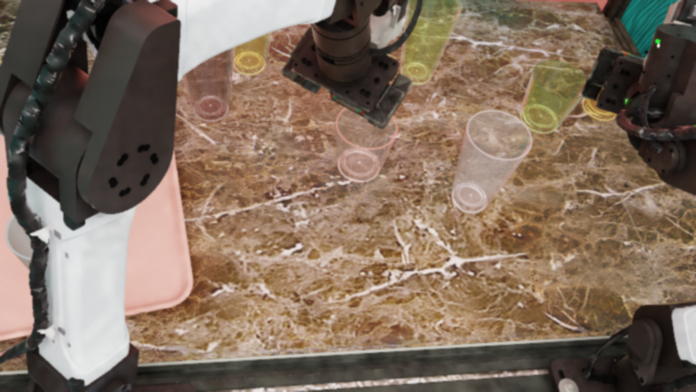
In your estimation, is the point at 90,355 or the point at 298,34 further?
the point at 298,34

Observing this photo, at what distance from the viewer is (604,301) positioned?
78.2cm

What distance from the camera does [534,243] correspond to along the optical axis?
2.702ft

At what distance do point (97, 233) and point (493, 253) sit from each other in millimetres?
553

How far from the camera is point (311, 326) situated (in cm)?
71.5

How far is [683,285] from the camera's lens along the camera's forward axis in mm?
811

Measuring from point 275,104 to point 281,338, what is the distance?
15.06 inches

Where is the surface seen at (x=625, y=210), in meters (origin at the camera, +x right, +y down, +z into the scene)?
(0.410, 0.021, 0.878)

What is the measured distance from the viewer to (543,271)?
798mm

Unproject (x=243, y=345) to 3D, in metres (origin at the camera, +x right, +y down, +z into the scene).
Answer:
(-0.122, 0.173, 0.691)

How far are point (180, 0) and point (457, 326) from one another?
533mm

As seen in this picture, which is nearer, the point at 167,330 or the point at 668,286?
the point at 167,330

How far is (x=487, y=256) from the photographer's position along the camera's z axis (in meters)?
0.80

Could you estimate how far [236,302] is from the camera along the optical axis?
722 mm

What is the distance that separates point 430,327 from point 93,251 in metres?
0.44

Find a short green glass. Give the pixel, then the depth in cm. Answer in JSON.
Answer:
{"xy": [564, 82], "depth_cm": 93.9}

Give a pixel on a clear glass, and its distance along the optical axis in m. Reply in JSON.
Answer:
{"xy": [505, 138], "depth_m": 0.790}

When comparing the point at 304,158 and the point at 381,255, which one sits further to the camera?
the point at 304,158

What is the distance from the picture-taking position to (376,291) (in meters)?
0.75
